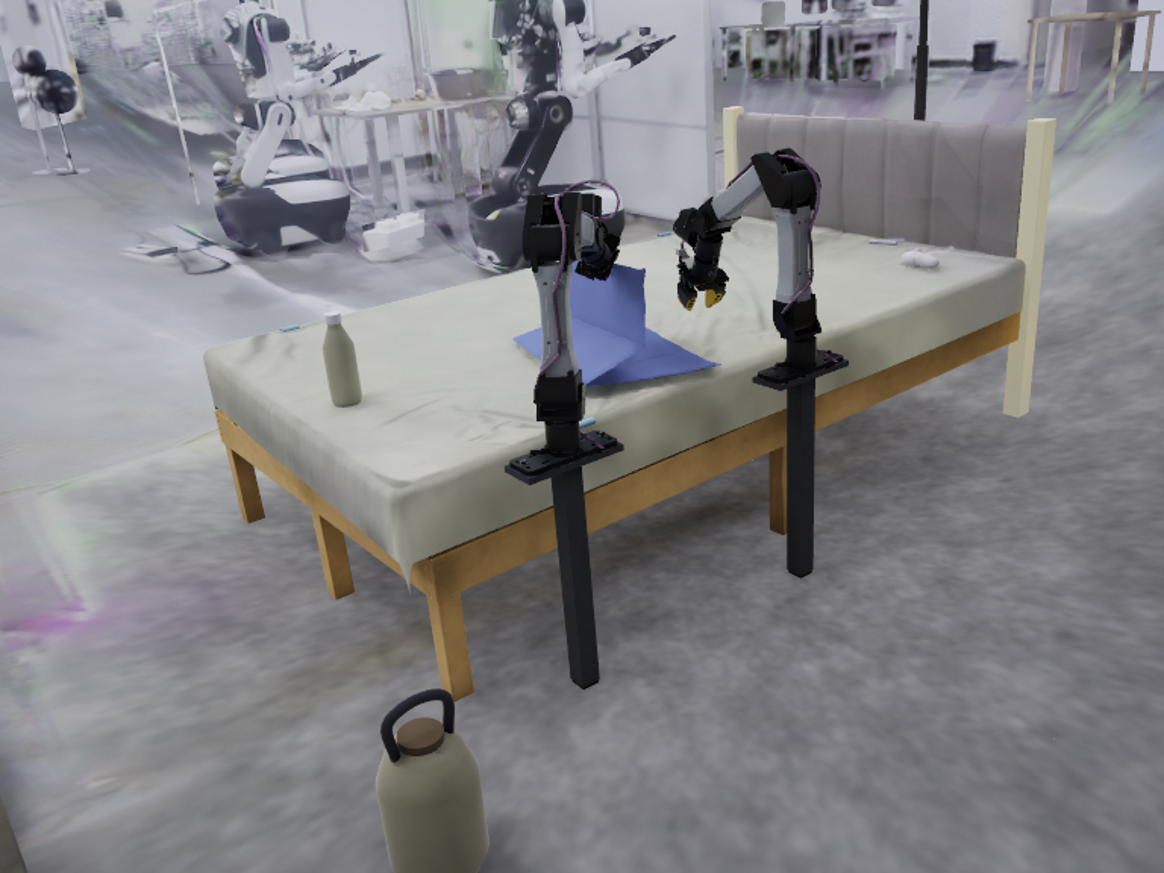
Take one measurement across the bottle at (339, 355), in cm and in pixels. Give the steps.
Physical span: about 20.8 cm
Edges: (332, 310), (348, 407)
Span in pixels = sqrt((348 - 332)^2 + (407 - 310)^2) = 98 px
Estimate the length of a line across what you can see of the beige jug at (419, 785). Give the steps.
Physical span: about 15.7 cm
Edges: (376, 791), (480, 777)
Span in pixels = sqrt((480 - 376)^2 + (791 - 777)^2) = 105 px
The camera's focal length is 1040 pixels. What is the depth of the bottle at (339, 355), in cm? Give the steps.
Depth = focal length * physical span / span in pixels = 1040 * 20.8 / 98 = 220.7 cm
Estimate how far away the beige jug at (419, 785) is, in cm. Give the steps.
Depth = focal length * physical span / span in pixels = 1040 * 15.7 / 105 = 155.5 cm
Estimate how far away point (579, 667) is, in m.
2.027
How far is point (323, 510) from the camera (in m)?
2.289
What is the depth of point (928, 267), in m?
2.893
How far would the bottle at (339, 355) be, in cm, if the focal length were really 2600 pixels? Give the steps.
Depth = focal length * physical span / span in pixels = 2600 * 20.8 / 98 = 551.8 cm
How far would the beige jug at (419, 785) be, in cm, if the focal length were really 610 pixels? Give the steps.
Depth = focal length * physical span / span in pixels = 610 * 15.7 / 105 = 91.2 cm
